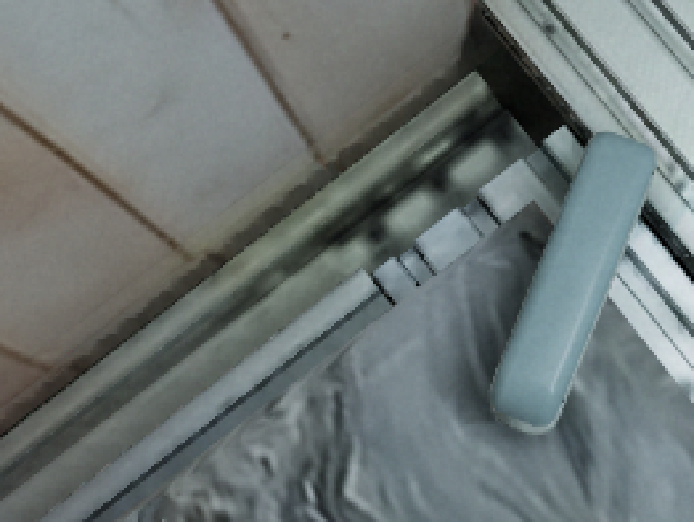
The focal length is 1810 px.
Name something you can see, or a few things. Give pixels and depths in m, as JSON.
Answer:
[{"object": "pale blue stapler", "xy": [581, 282], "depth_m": 0.604}]

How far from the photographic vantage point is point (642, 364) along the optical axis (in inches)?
25.19

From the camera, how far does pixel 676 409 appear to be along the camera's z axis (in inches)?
25.05

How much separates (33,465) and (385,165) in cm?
18.2

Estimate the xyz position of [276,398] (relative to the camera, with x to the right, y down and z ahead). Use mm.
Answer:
(-25, 50, 650)

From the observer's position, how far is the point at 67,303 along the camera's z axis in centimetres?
65.8

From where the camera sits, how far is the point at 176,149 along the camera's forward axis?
1.975 feet

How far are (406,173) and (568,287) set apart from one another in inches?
4.68

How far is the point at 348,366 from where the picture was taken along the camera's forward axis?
2.129 feet

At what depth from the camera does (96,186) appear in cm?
58.4

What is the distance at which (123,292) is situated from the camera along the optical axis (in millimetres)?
688

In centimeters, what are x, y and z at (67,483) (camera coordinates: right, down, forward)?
(-10.8, 8.6, 69.5)

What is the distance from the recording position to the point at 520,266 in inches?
25.56

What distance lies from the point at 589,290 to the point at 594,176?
40 millimetres
